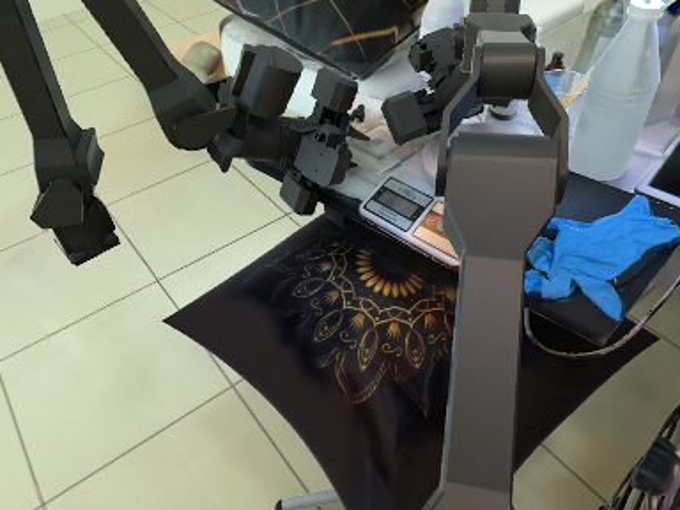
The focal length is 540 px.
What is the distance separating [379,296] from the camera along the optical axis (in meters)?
0.676

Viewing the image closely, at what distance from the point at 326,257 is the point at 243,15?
673 mm

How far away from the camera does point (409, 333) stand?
63.8cm

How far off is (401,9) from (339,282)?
62.9 cm

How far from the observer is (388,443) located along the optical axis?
22.84 inches

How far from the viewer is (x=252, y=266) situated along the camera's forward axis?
0.798 meters

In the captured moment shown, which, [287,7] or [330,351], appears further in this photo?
[287,7]

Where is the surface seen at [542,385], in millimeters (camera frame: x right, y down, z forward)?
(232, 149, 619)

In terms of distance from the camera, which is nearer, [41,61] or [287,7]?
[41,61]

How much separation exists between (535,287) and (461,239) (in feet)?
0.899

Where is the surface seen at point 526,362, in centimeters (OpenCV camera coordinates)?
(21.5, 12.3, 62.2)

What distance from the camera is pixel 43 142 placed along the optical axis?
1.899ft

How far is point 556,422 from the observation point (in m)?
0.628

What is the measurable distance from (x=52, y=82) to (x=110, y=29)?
3.80 inches

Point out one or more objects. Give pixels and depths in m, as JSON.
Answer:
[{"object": "black rectangular board", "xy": [585, 323], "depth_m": 0.556}, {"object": "white plastic bottle", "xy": [625, 68], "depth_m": 0.634}, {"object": "blue glove", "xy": [638, 239], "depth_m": 0.605}]

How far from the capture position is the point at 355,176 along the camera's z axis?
0.752 metres

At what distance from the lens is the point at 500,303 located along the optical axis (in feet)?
1.085

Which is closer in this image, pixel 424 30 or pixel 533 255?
pixel 533 255
